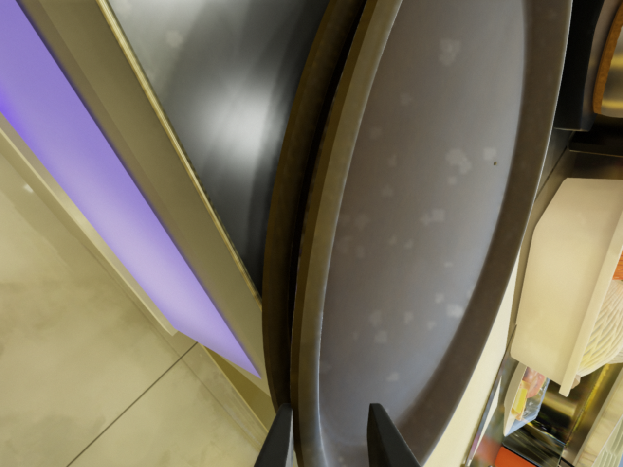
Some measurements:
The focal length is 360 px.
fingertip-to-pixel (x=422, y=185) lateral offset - right: 4.9 cm
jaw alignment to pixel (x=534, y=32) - right: 15.4 cm, then up: 10.3 cm
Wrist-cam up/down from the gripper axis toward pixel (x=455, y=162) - up
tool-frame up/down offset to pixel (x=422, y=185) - up: 3.4 cm
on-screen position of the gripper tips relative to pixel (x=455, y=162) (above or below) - below
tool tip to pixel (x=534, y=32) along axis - 22.9 cm
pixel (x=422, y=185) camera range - 18.0 cm
